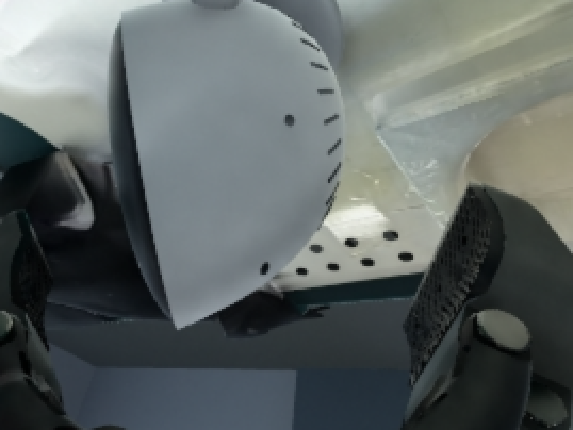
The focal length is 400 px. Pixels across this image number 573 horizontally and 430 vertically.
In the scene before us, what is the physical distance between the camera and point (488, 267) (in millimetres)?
88

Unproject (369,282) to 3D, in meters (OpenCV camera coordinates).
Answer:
(0.060, 0.047, 0.389)

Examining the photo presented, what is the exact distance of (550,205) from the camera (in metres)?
0.28

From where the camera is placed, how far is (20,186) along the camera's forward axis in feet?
0.86

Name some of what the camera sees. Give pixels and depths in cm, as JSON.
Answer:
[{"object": "white dome", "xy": [218, 77], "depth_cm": 9.9}]

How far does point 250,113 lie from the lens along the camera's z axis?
4.02 inches

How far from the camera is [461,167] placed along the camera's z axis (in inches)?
8.80

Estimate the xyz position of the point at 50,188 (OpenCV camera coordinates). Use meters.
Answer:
(-0.172, -0.023, 0.255)

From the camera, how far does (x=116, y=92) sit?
3.75 inches

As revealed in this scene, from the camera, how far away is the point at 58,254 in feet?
0.87

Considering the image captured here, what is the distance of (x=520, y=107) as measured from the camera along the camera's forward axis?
190mm

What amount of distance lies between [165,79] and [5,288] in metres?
0.06
